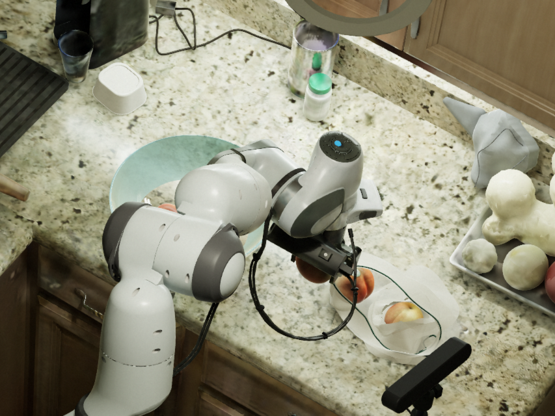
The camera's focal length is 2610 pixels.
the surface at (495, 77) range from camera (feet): 13.6
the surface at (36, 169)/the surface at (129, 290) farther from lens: surface at (36, 169)
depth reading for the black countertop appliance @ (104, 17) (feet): 15.5
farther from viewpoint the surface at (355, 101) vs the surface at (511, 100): surface at (355, 101)
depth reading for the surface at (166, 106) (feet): 15.7
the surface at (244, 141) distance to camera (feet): 15.6
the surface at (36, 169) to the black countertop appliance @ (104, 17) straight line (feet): 1.0
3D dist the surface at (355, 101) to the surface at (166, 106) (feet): 1.2
